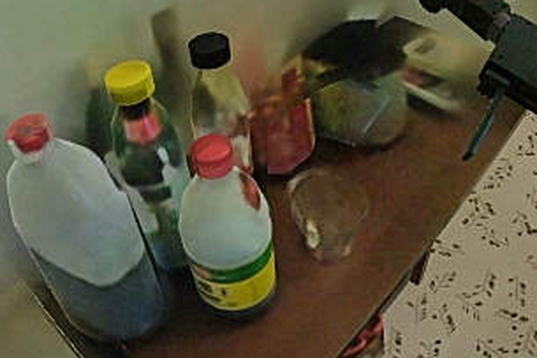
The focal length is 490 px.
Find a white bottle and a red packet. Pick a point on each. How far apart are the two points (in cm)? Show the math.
White bottle: pixel (243, 283), depth ≈ 45.2 cm
Red packet: pixel (282, 145), depth ≈ 63.7 cm
Offset in the image plane ≈ 13.4 cm
Depth offset = 63.7 - 45.2 = 18.5 cm
Straight-line distance = √(offset in the image plane² + depth offset²) = √(13.4² + 18.5²) = 22.8 cm
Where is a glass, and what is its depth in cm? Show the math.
Position in the image: (314, 212)
Edge pixels: (290, 212), (369, 212)
Apparent span = 369 - 290 = 79 px
Actual span ≈ 9.1 cm
Depth = focal length · actual span / apparent span = 490 · 9.1 / 79 = 56.4 cm
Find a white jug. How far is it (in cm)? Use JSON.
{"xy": [67, 191], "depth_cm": 35.7}
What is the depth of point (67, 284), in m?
0.400
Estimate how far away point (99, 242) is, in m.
0.379
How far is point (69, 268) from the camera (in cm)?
38.4
